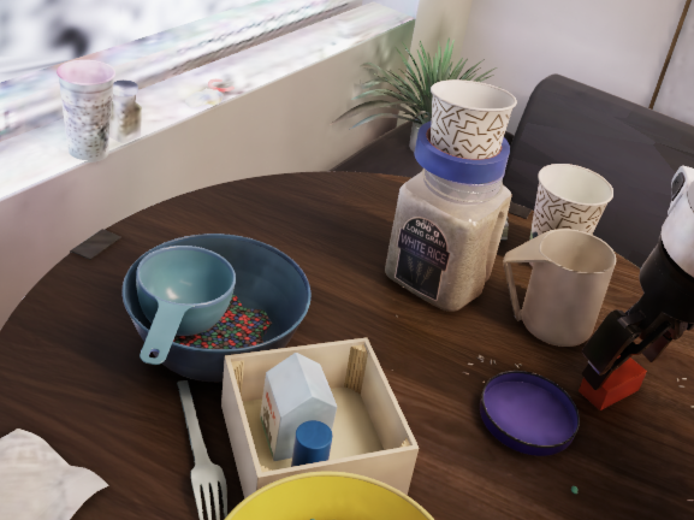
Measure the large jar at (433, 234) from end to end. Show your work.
True size ≈ 12.4 cm
Edge pixels: (392, 227), (497, 247)
Apparent size = √((497 − 392)² + (247 − 227)²) = 107 px
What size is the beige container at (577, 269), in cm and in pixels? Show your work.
True size ≈ 12.0 cm
Edge pixels: (534, 335), (570, 228)
Apparent size = √((570 − 534)² + (335 − 228)²) = 113 px
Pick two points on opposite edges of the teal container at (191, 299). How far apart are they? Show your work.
True size ≈ 8.0 cm
Edge pixels: (140, 306), (229, 301)
Apparent size = √((229 − 140)² + (306 − 301)²) = 89 px
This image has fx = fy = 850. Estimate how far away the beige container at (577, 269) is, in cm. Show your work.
Depth = focal length × true size / apparent size = 850 × 12.0 / 113 = 90.3 cm
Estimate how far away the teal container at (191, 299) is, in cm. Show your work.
Depth = focal length × true size / apparent size = 850 × 8.0 / 89 = 76.4 cm
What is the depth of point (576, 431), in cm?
78.5
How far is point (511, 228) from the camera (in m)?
1.09
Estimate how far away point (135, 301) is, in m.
0.80
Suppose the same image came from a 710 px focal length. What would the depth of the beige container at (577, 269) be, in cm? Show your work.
Depth = focal length × true size / apparent size = 710 × 12.0 / 113 = 75.4 cm
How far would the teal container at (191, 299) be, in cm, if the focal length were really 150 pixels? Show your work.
Depth = focal length × true size / apparent size = 150 × 8.0 / 89 = 13.5 cm
